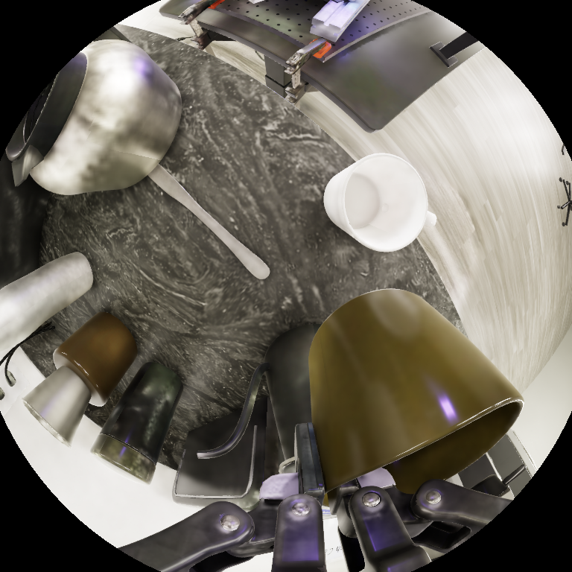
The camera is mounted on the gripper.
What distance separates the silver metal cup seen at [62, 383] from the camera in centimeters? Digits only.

14.0

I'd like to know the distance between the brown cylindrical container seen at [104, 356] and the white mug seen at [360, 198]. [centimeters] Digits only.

37.5

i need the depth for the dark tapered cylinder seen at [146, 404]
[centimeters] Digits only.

22.1

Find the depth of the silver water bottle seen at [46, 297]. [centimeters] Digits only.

14.0

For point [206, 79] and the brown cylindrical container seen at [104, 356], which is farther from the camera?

brown cylindrical container seen at [104, 356]

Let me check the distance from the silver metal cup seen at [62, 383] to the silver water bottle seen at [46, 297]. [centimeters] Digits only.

10.6

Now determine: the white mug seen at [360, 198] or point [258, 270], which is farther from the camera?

point [258, 270]

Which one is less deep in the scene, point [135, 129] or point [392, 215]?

point [135, 129]

